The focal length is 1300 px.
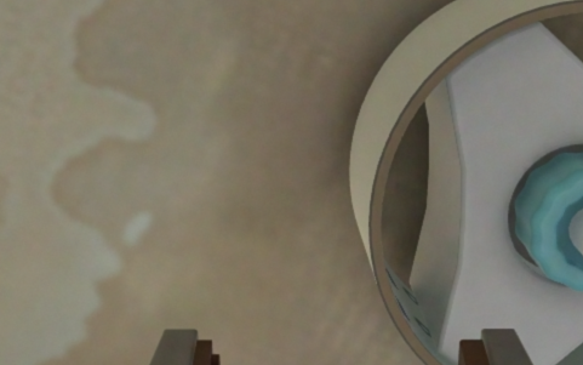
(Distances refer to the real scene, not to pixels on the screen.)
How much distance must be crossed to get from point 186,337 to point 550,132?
3.85 inches

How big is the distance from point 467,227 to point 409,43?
4.5 cm

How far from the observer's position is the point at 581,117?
0.781 feet

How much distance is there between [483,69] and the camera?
235 millimetres

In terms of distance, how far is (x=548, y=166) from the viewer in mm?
241

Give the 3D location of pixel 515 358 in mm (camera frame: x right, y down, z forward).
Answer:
(28, 22, 162)

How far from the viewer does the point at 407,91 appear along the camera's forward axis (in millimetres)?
238

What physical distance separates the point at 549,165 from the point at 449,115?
21 millimetres

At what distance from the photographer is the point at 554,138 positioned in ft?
0.784

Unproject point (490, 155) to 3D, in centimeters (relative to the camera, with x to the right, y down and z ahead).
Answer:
(3.7, -0.5, 23.9)

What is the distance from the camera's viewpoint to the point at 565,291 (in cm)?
24.6

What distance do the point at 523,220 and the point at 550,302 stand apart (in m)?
0.019

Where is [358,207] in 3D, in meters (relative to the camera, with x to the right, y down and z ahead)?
(0.013, 0.005, 0.261)

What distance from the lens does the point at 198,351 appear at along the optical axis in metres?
0.167

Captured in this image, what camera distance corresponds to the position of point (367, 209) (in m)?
0.240

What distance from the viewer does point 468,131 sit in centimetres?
23.8

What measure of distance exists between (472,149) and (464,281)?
1.00 inches
